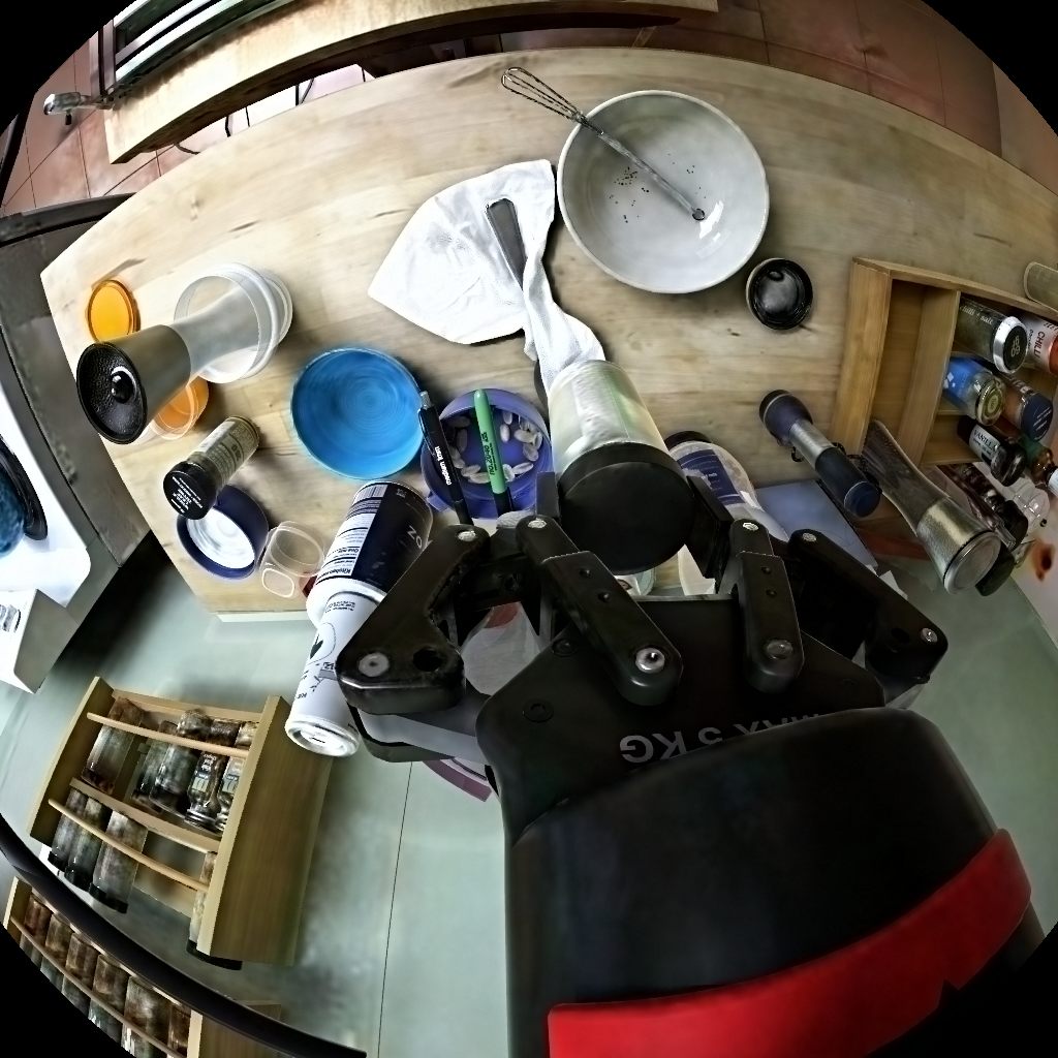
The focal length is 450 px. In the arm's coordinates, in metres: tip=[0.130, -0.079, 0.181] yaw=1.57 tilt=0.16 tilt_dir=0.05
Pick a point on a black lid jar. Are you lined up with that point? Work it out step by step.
Black lid jar: at (596, 399)
Spot straight below the gripper: (590, 404)
Offset right in the picture ≈ -0.006 m
Offset up in the picture ≈ 0.025 m
Picture right, in the arm's axes = (cos(yaw), sin(yaw)) = (cos(1.57), sin(1.57)) = (0.001, 1.000)
Picture up, in the arm's axes = (-sin(yaw), cos(yaw)) = (-1.000, 0.001)
Move = offset right × picture right + offset up × picture up = -0.006 × (0.001, 1.000) + 0.025 × (-1.000, 0.001) = (-0.025, -0.006) m
Goal = tip + move = (0.130, -0.079) + (-0.025, -0.006) = (0.105, -0.085) m
Distance to move = √((-0.025)² + (-0.006)²) = 0.026 m
Lined up (within 0.02 m)? 0.026 ≥ 0.02, so no
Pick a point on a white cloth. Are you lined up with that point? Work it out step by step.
White cloth: at (442, 239)
Spot straight below the gripper: (590, 404)
Offset right in the picture ≈ -0.096 m
Offset up in the picture ≈ 0.083 m
Picture right, in the arm's axes = (cos(yaw), sin(yaw)) = (cos(1.57), sin(1.57)) = (0.001, 1.000)
Picture up, in the arm's axes = (-sin(yaw), cos(yaw)) = (-1.000, 0.001)
Move = offset right × picture right + offset up × picture up = -0.096 × (0.001, 1.000) + 0.083 × (-1.000, 0.001) = (-0.083, -0.096) m
Goal = tip + move = (0.130, -0.079) + (-0.083, -0.096) = (0.047, -0.175) m
Distance to move = √((-0.083)² + (-0.096)²) = 0.127 m
Lined up (within 0.02 m)? 0.127 ≥ 0.02, so no
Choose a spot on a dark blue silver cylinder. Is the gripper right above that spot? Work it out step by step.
Dark blue silver cylinder: at (797, 432)
Spot straight below the gripper: (590, 404)
Offset right in the picture ≈ 0.187 m
Offset up in the picture ≈ -0.042 m
Picture right, in the arm's axes = (cos(yaw), sin(yaw)) = (cos(1.57), sin(1.57)) = (0.001, 1.000)
Picture up, in the arm's axes = (-sin(yaw), cos(yaw)) = (-1.000, 0.001)
Move = offset right × picture right + offset up × picture up = 0.187 × (0.001, 1.000) + (-0.042) × (-1.000, 0.001) = (0.042, 0.187) m
Goal = tip + move = (0.130, -0.079) + (0.042, 0.187) = (0.172, 0.108) m
Distance to move = √(0.042² + 0.187²) = 0.192 m
Lined up (within 0.02 m)? 0.192 ≥ 0.02, so no
